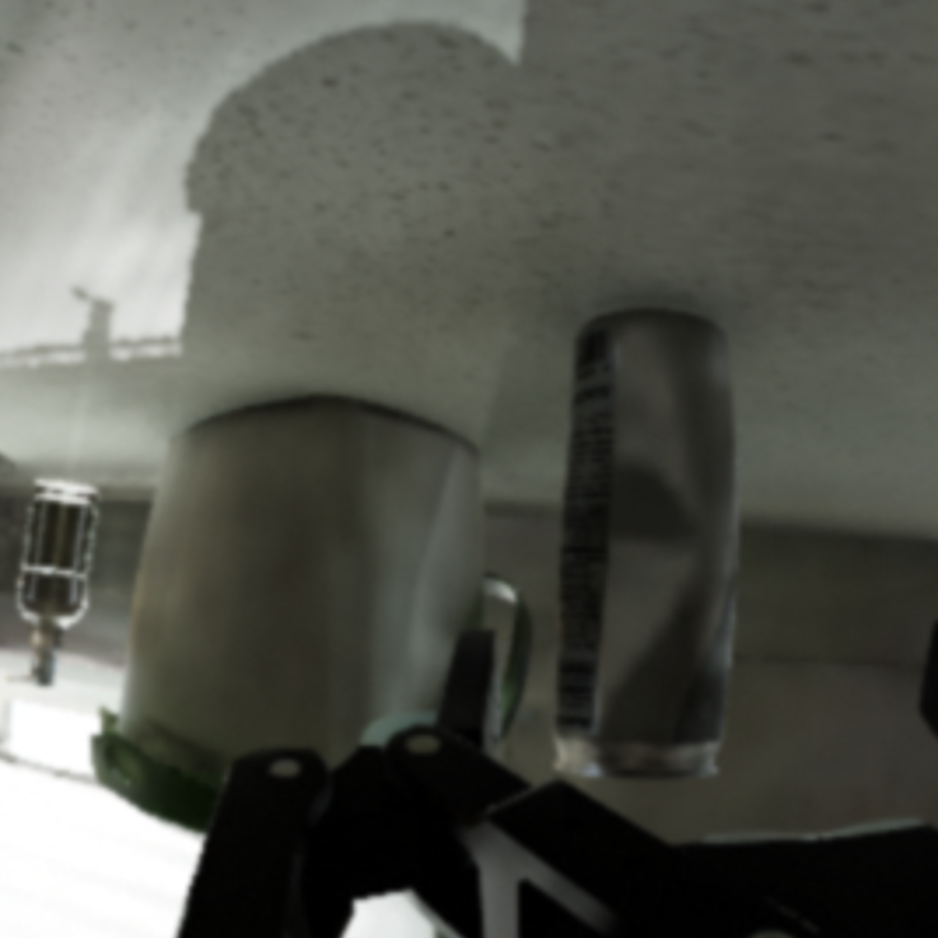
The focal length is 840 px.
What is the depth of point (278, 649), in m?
0.373
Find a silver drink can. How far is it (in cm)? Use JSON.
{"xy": [614, 530], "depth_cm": 26.7}
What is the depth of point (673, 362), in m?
0.265
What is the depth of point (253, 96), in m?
0.169
